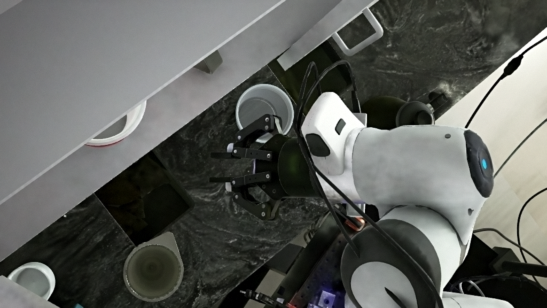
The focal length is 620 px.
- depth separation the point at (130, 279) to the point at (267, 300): 0.21 metres
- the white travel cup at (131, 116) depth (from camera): 0.65 metres
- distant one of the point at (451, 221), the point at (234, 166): the point at (234, 166)
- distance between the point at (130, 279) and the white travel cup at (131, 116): 0.57 metres
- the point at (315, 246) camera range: 1.43 metres
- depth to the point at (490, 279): 1.53 metres
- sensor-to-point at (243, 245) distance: 1.27 metres
